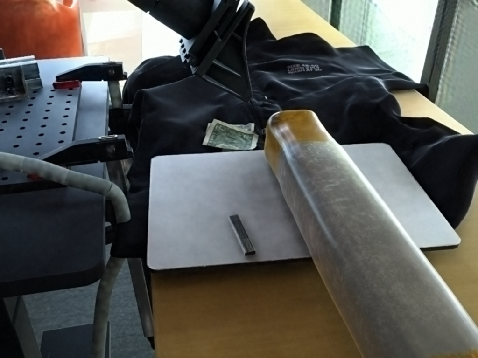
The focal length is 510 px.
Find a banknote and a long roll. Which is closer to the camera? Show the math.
Banknote: pixel (218, 138), depth ≈ 66.2 cm
Long roll: pixel (305, 164), depth ≈ 48.2 cm
Depths: 48.2 < 66.2
Closer to the camera: long roll
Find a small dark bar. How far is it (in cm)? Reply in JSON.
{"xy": [236, 223], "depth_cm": 49.6}
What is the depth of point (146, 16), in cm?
131.4
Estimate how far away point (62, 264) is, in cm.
42.9
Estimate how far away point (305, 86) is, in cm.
80.8
